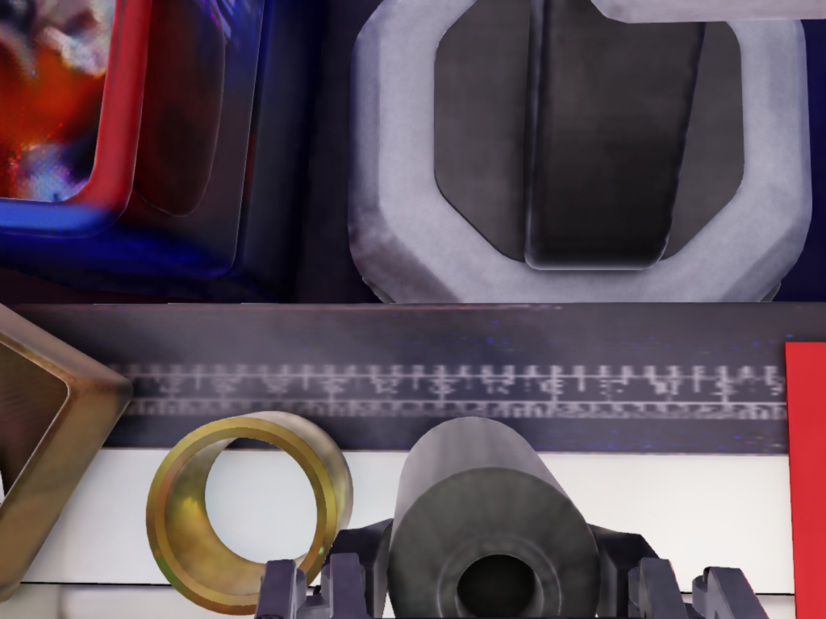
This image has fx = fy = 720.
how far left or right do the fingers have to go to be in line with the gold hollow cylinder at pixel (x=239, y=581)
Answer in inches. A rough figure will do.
4 inches to the left
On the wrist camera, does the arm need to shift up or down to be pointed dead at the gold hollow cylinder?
Down
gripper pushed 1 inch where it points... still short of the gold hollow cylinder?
Yes
